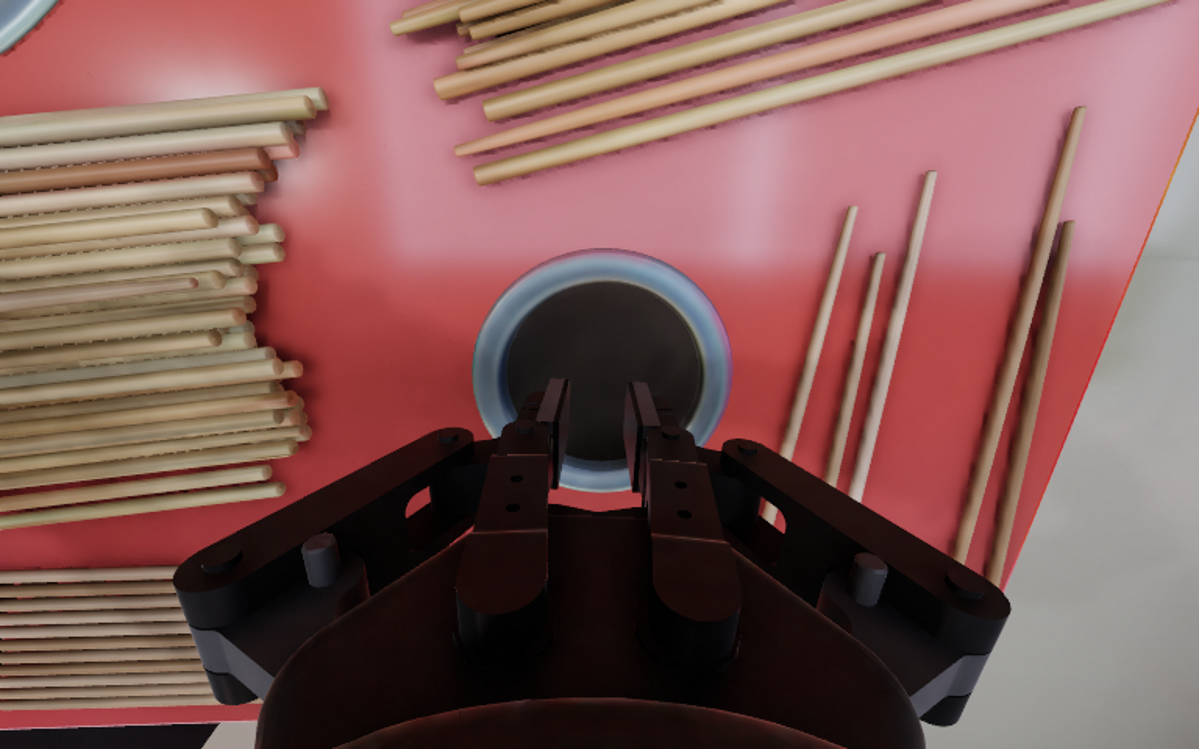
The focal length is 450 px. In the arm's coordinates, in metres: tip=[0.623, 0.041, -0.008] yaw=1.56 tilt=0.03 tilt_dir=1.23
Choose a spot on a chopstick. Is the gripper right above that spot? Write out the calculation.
Chopstick: at (202, 145)
Spot straight below the gripper: (594, 354)
Gap right in the picture: about -0.149 m
Gap up in the picture: about 0.080 m
Picture right, in the arm's axes = (cos(yaw), sin(yaw)) = (cos(1.56), sin(1.56)) = (0.011, 1.000)
Picture up, in the arm's axes = (-sin(yaw), cos(yaw)) = (-1.000, 0.011)
Move = gap right * picture right + gap up * picture up = -0.149 * (0.011, 1.000) + 0.080 * (-1.000, 0.011) = (-0.082, -0.148) m
New position = tip + move = (0.623, 0.041) + (-0.082, -0.148) = (0.541, -0.107) m
Distance to move = sqrt((-0.082)^2 + (-0.148)^2) = 0.169 m
Lined up (within 0.02 m)? 0.169 >= 0.02, so no
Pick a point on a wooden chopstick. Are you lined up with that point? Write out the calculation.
Wooden chopstick: at (814, 354)
Spot straight below the gripper: (594, 354)
Gap right in the picture: about 0.101 m
Gap up in the picture: about 0.007 m
Picture right, in the arm's axes = (cos(yaw), sin(yaw)) = (cos(1.56), sin(1.56)) = (0.011, 1.000)
Picture up, in the arm's axes = (-sin(yaw), cos(yaw)) = (-1.000, 0.011)
Move = gap right * picture right + gap up * picture up = 0.101 * (0.011, 1.000) + 0.007 * (-1.000, 0.011) = (-0.006, 0.101) m
New position = tip + move = (0.623, 0.041) + (-0.006, 0.101) = (0.617, 0.142) m
Distance to move = sqrt((-0.006)^2 + 0.101^2) = 0.101 m
Lined up (within 0.02 m)? 0.101 >= 0.02, so no
